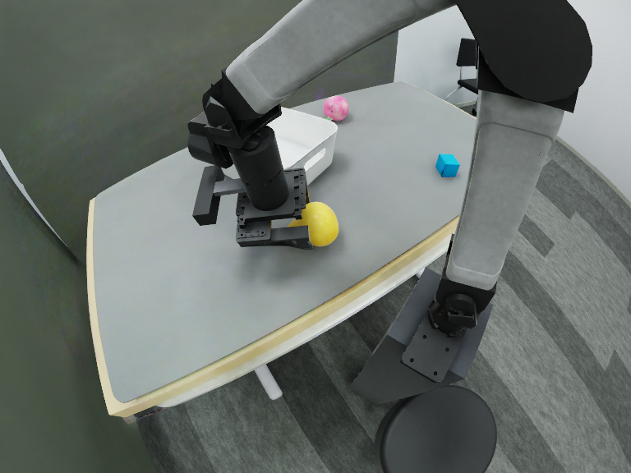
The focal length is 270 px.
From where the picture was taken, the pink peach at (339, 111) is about 68.6 centimeters away.
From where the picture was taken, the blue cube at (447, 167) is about 54.7 centimeters away.
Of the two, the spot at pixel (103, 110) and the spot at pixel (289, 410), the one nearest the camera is the spot at pixel (103, 110).
